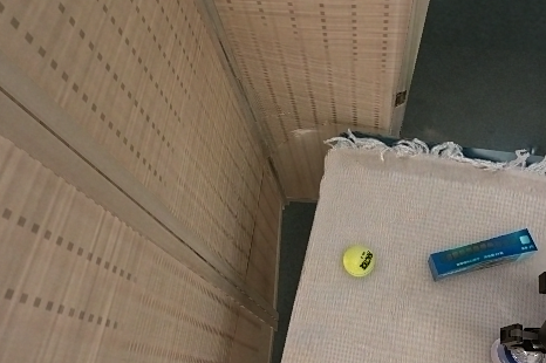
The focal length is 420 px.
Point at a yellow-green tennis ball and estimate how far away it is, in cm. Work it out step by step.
Location: (359, 264)
Edge pixels: (343, 260), (374, 260)
Span in the image = 374 - 343 = 31 px
Real span ≈ 6.4 cm
Distance from the camera = focal length * real span / span in the image = 420 * 6.4 / 31 = 86.7 cm
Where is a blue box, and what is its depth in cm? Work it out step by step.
Location: (520, 240)
Edge pixels: (430, 269), (534, 241)
Span in the image = sqrt((534 - 430)^2 + (269 - 241)^2) = 108 px
Real span ≈ 21.5 cm
Distance from the camera = focal length * real span / span in the image = 420 * 21.5 / 108 = 83.6 cm
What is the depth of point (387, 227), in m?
0.943
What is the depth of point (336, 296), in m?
0.879
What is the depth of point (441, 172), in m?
0.997
